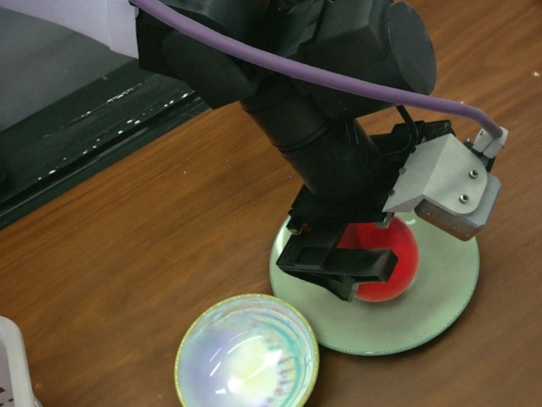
Compared with the spot at x=167, y=223, the spot at x=42, y=137 is farther from the lens by 5 in.
The spot at x=213, y=9 has a depth from the camera of 14 in.
Of the spot at x=192, y=371 and the spot at x=201, y=163, the shallower in depth is the spot at x=192, y=371.
